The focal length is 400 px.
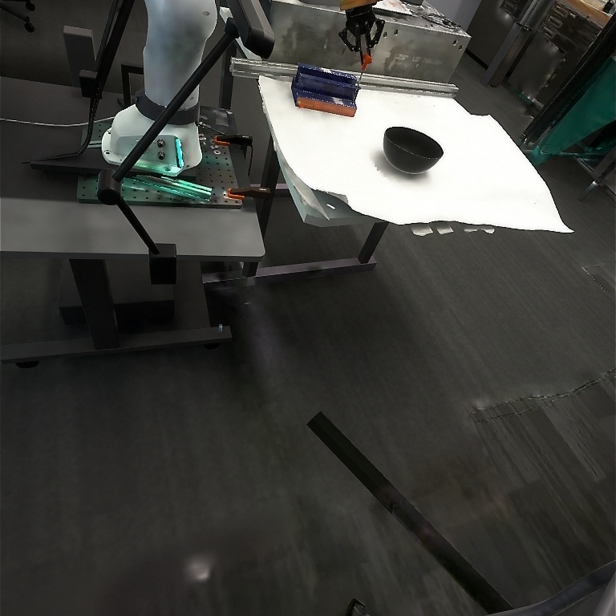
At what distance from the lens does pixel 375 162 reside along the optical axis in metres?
1.13

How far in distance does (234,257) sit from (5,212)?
454 mm

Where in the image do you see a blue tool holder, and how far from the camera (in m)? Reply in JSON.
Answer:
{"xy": [320, 93], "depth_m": 1.230}

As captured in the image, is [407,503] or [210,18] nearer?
[210,18]

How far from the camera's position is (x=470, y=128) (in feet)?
4.73

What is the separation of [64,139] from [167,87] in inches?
13.86

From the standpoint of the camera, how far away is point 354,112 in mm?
1253

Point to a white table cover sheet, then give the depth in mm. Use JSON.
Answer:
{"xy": [474, 154], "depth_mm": 1318}

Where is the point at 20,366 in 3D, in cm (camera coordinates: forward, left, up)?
(139.4, 99.5, -20.4)

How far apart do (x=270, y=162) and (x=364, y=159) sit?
1.329 ft

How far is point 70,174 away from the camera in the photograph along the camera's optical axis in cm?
88.7

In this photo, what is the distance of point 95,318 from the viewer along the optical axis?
1284 millimetres

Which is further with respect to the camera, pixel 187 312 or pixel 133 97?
pixel 187 312

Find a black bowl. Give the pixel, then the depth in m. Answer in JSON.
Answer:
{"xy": [408, 143], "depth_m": 1.185}

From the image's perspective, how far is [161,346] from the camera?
1507mm

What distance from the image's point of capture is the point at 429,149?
3.821 feet

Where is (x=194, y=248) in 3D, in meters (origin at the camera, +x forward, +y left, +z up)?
(0.873, 0.246, 0.129)

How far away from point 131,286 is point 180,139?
2.488ft

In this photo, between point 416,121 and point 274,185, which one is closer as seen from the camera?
point 416,121

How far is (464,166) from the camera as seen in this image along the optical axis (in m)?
1.25
